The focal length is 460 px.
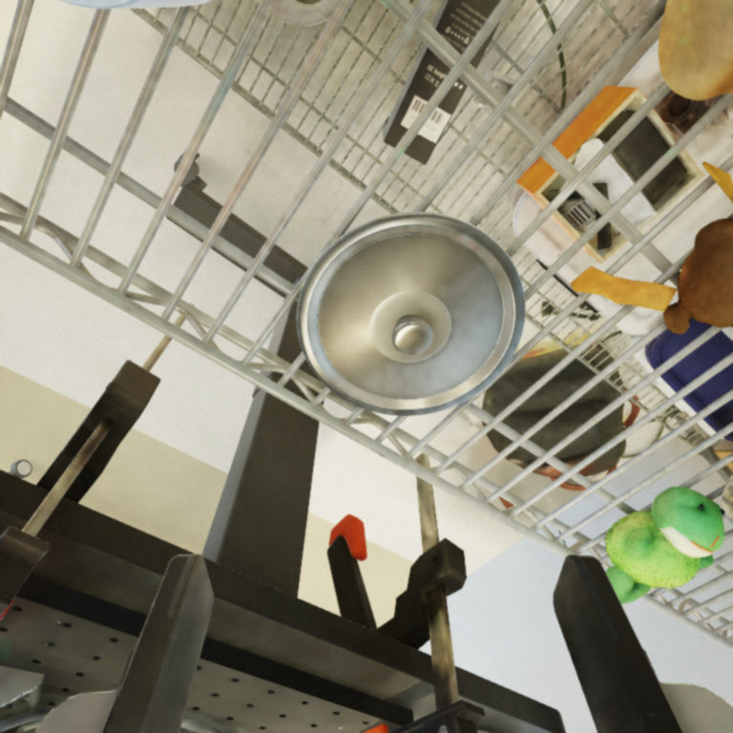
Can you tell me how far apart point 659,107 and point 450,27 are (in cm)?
25.2

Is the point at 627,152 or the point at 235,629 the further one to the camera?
the point at 627,152

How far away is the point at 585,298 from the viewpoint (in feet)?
0.647

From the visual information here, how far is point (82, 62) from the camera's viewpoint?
0.498 ft

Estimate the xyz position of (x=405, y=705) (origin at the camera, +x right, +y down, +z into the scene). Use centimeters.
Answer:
(2.7, 24.1, 32.9)

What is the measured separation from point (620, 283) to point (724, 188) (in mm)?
45

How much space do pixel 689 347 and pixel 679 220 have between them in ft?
1.656

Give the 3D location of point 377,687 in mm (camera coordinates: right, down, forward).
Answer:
(7, 217, 313)

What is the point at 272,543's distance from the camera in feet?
1.343

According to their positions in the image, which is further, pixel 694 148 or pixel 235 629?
pixel 694 148

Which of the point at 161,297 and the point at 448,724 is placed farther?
the point at 448,724

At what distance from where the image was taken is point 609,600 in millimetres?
96

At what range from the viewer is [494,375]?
0.213m

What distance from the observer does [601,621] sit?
9.3cm

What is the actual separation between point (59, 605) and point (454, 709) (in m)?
0.231

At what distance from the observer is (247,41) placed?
149 millimetres

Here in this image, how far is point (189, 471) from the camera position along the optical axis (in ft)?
4.105

